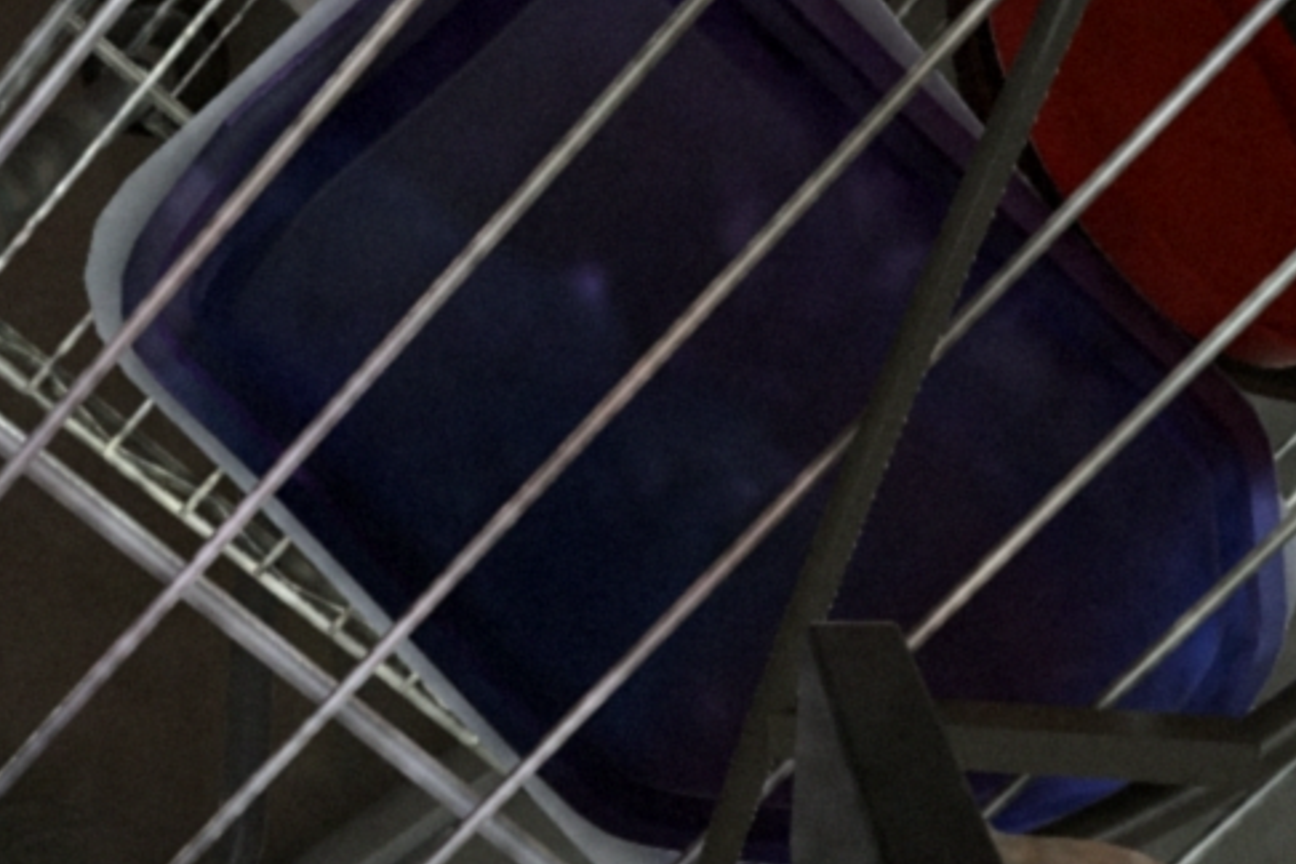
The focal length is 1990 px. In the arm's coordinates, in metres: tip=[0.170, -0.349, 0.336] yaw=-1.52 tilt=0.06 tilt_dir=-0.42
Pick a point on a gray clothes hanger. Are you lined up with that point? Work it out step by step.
Gray clothes hanger: pixel (868, 457)
Spot straight below the gripper: (396, 147)
Offset right in the image: about 0.067 m
Offset up in the image: about -0.018 m
Image right, in the arm's axes = (cos(yaw), sin(yaw)) = (cos(-1.52), sin(-1.52)) = (0.051, -0.999)
Image up, in the arm's axes = (-sin(yaw), cos(yaw)) = (0.999, 0.051)
Move = offset right * image right + offset up * image up = 0.067 * (0.051, -0.999) + (-0.018) * (0.999, 0.051) = (-0.015, -0.068) m
Goal = tip + move = (0.170, -0.349) + (-0.015, -0.068) = (0.155, -0.417) m
Length of the move = sqrt((-0.015)^2 + (-0.068)^2) = 0.070 m
Lined up (within 0.02 m)? 0.070 >= 0.02, so no
